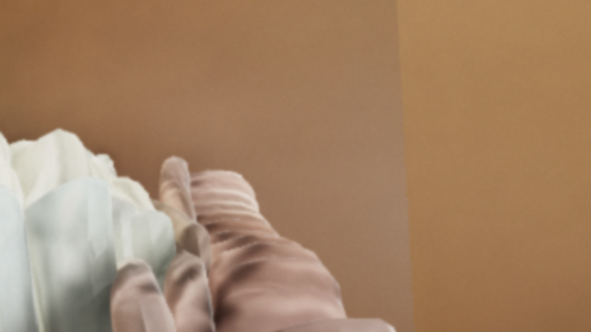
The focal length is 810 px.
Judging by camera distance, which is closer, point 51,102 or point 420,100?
point 51,102

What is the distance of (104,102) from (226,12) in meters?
0.121

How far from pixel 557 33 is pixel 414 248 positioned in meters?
0.240

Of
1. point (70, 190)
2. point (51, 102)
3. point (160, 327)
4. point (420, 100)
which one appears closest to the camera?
point (160, 327)

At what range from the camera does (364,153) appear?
714mm

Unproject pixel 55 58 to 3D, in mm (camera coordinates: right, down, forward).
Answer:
(-179, -80, 591)

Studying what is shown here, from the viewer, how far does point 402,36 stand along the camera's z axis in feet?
2.333

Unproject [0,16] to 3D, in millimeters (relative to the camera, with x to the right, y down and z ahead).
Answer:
(-214, -109, 570)

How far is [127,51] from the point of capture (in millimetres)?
613

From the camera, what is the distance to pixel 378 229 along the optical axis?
0.731 m

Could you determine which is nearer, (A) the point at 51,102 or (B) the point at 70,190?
(B) the point at 70,190

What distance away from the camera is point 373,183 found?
722mm

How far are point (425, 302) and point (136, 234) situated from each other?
0.448 meters

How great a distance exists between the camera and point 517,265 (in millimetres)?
799

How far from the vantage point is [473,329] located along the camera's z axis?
790mm

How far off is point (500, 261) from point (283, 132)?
0.256 meters

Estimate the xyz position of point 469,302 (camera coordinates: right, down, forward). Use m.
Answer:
(0.160, 0.126, 0.783)

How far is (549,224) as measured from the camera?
0.807 meters

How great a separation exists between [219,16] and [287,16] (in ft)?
0.192

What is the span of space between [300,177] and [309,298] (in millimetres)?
356

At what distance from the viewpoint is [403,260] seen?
747mm

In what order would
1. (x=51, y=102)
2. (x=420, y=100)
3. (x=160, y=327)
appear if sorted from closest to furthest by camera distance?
(x=160, y=327)
(x=51, y=102)
(x=420, y=100)
